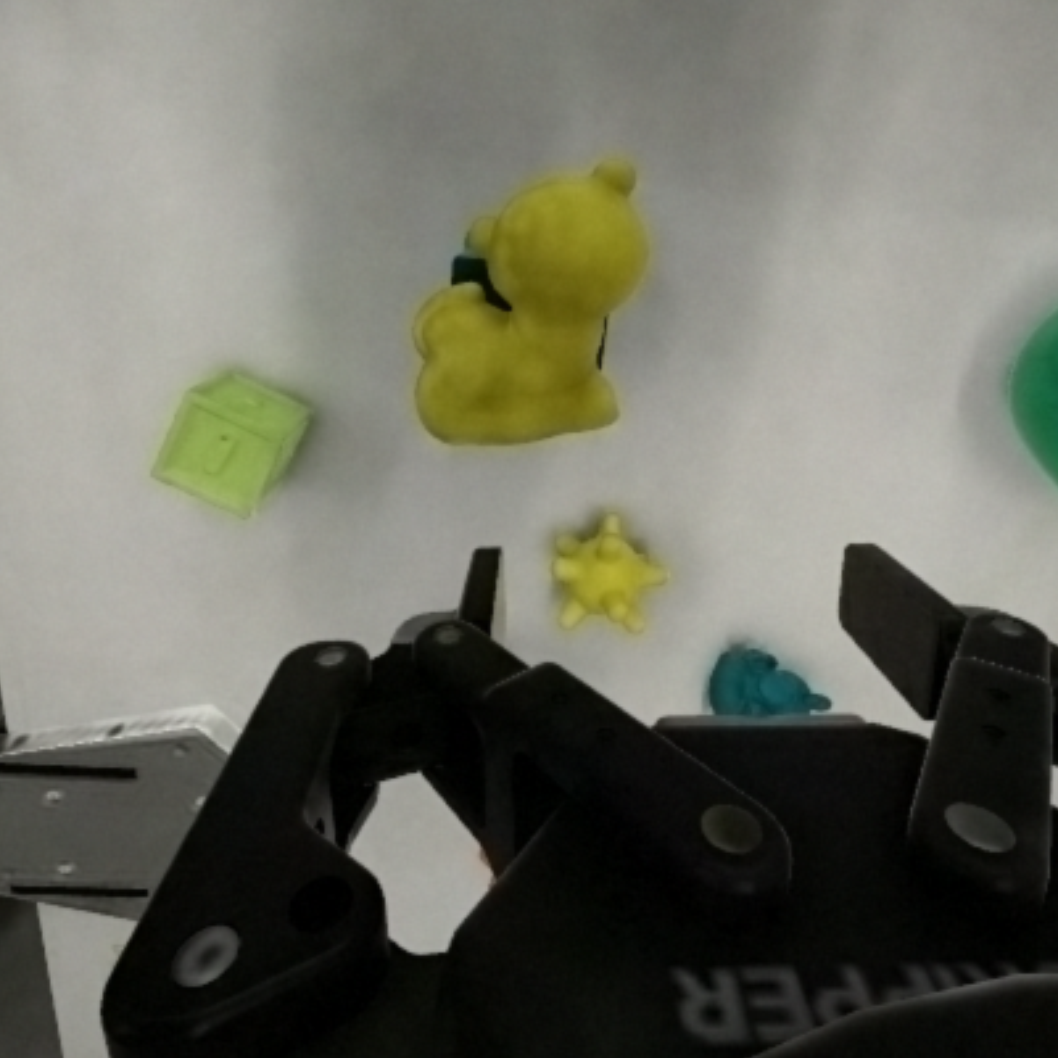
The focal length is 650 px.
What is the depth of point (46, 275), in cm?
35.8
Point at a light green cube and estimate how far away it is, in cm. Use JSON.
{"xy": [244, 441], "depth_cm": 33.9}
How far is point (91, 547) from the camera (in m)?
0.411
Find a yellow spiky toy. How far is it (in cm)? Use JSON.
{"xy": [608, 589], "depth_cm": 37.8}
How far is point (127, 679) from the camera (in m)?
0.443
